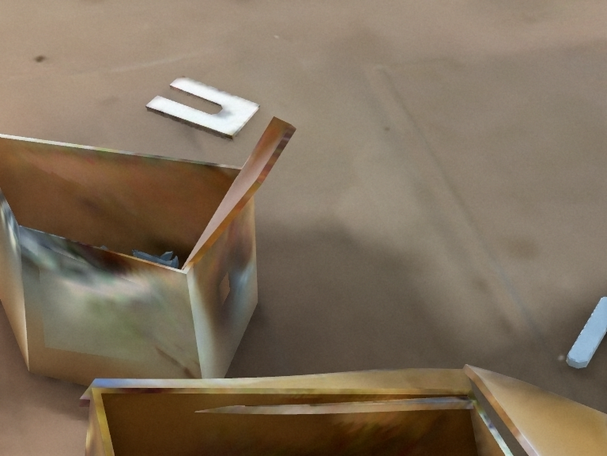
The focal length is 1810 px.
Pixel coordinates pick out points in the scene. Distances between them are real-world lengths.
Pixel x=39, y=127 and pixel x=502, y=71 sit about 258 millimeters from each other.
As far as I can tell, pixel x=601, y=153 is 948 millimeters from the camera.
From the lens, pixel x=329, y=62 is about 1008 millimeters away.
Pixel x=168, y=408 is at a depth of 655 millimeters.
